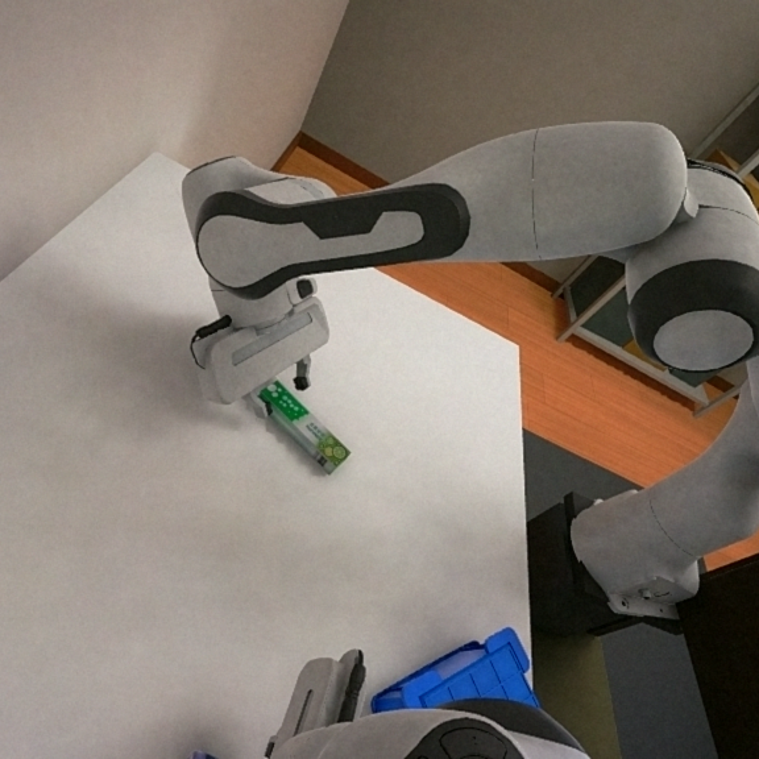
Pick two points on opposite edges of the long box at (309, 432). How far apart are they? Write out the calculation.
True span ≈ 14.2 cm
Edges: (264, 388), (341, 464)
Apparent span = √((341 − 264)² + (464 − 388)²) = 108 px
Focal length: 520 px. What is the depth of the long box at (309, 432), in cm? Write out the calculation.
Distance = focal length × true span ÷ apparent span = 520 × 14.2 ÷ 108 = 68.4 cm
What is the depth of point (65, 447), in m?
0.55
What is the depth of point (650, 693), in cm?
169.0
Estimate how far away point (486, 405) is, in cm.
92.5
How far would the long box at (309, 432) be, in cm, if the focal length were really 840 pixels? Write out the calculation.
Distance = focal length × true span ÷ apparent span = 840 × 14.2 ÷ 108 = 110.4 cm
